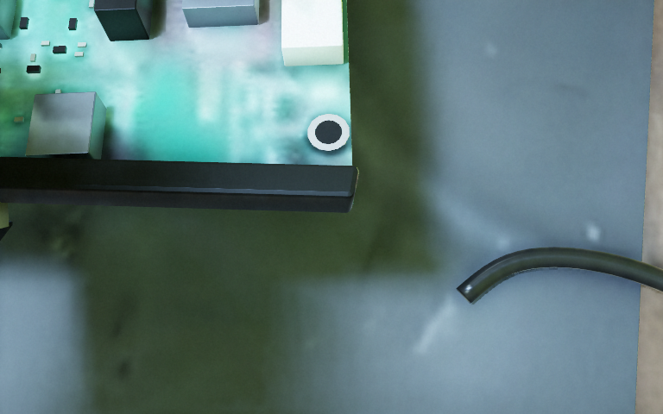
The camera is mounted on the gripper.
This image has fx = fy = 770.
[request] Depth estimate for the surface at [416, 335], please. Reply in plain English.
[reply] About 21.2 centimetres from the camera.
[request] Range to the surface at [428, 228]? Reply in plain English.
[reply] Around 22.1 centimetres.
[request] Give an estimate of the distance between the surface at [389, 238] and the surface at [364, 185]. Reply in plain English.
[reply] Roughly 1.8 centimetres in a straight line.
[request] Could you estimate how far the surface at [636, 370] is from the camera? Reply in plain English.
[reply] It's about 20.5 centimetres away.
[request] Camera distance of the surface at [362, 154]? Reply in plain English.
[reply] 22.9 centimetres from the camera.
[request] Looking at this photo, what's the depth of the surface at [389, 238]? Reply in plain English.
[reply] Its depth is about 22.1 centimetres.
[request] Please report the distance between the lens and the surface at [364, 185]. Reply in plain English.
[reply] The surface at [364, 185] sits about 22.6 centimetres away.
